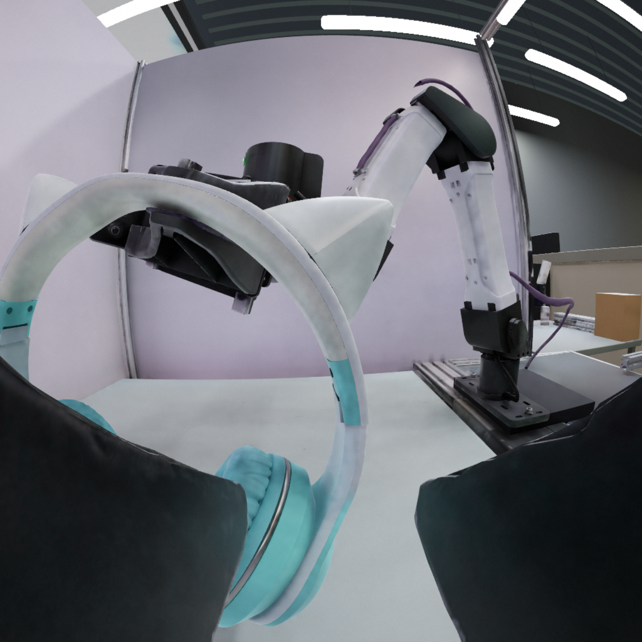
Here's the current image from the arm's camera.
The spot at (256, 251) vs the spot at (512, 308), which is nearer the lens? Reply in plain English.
From the camera's viewpoint, the closer of the spot at (256, 251) and the spot at (512, 308) is the spot at (256, 251).
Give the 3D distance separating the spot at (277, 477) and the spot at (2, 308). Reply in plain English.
The spot at (277, 477) and the spot at (2, 308) are 136 millimeters apart.
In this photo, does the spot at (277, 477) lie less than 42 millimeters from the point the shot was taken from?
no
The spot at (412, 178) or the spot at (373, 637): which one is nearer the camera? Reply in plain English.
Between the spot at (412, 178) and the spot at (373, 637), the lens is nearest to the spot at (373, 637).
